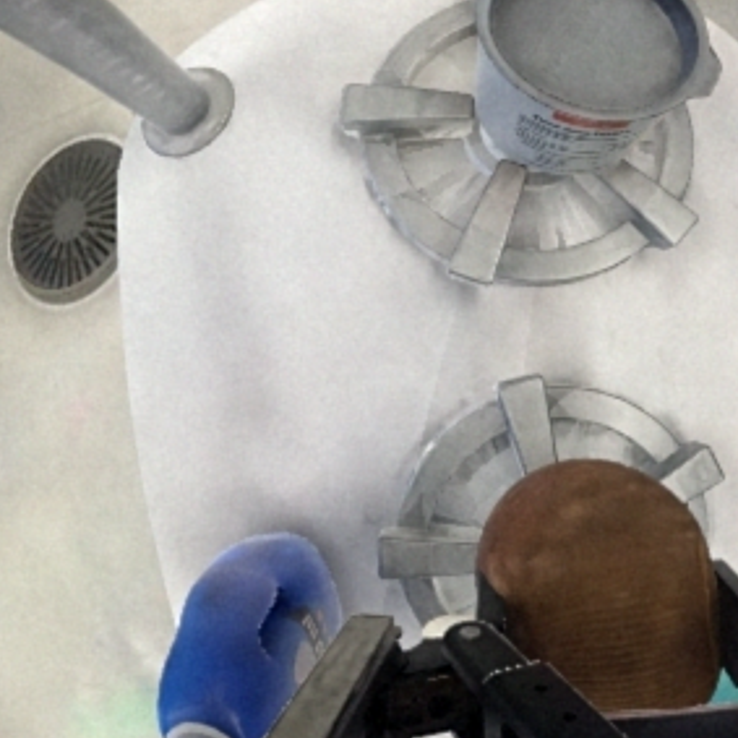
In this picture, how far from the camera is the point at (x=442, y=311)? Answer in a sentence.
=> I'd estimate 8.9 in.
In this picture, how far from the camera is the point at (x=170, y=681)? Answer in a sentence.
=> I'd estimate 5.5 in.
In this picture, how far from the camera is the point at (x=275, y=486)? Answer in a sentence.
=> I'd estimate 9.3 in.
In this picture, how far from the camera is the point at (x=692, y=504)? Answer in a sentence.
=> I'd estimate 7.9 in.
In this picture, how far from the camera is the point at (x=580, y=89)? Answer in a sentence.
=> I'd estimate 5.9 in.
In this picture, how far from the camera is the point at (x=400, y=418)? Answer in a sentence.
=> I'd estimate 9.0 in.
